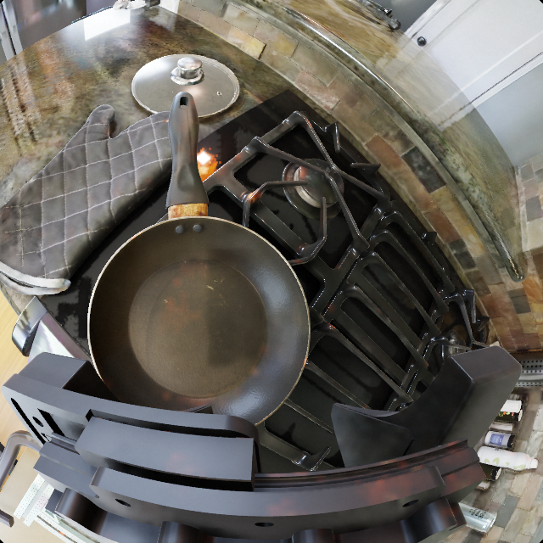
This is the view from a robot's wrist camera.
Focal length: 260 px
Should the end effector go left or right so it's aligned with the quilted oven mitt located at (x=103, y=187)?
The quilted oven mitt located at (x=103, y=187) is positioned to the gripper's left.
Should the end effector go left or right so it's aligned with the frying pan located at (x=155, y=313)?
The frying pan located at (x=155, y=313) is positioned to the gripper's left.
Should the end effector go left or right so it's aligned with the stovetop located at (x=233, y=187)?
The stovetop located at (x=233, y=187) is positioned to the gripper's left.
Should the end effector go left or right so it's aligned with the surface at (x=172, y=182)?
The surface at (x=172, y=182) is positioned to the gripper's left.
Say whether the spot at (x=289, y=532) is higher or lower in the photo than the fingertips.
The spot at (x=289, y=532) is lower in the photo.
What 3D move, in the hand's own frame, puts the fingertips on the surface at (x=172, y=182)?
The hand-frame displacement from the fingertips to the surface at (x=172, y=182) is 9.3 cm left, 13.0 cm up and 13.6 cm forward.
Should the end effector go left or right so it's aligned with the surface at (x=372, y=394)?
The surface at (x=372, y=394) is positioned to the gripper's right.
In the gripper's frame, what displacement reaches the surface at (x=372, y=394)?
The TCP reaches the surface at (x=372, y=394) after a tool-frame translation of 16.3 cm right, 18.3 cm down and 17.5 cm forward.
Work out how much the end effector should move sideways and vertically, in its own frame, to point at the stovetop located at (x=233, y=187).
The in-plane displacement from the gripper axis to the stovetop located at (x=233, y=187) amounts to 4.8 cm left and 12.1 cm up.
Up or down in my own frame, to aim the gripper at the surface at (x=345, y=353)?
To aim directly at the surface at (x=345, y=353), the end effector must shift, in its own frame, down.
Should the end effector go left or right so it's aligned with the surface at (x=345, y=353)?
The surface at (x=345, y=353) is positioned to the gripper's right.
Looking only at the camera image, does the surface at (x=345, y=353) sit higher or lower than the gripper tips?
The surface at (x=345, y=353) is higher in the camera image.
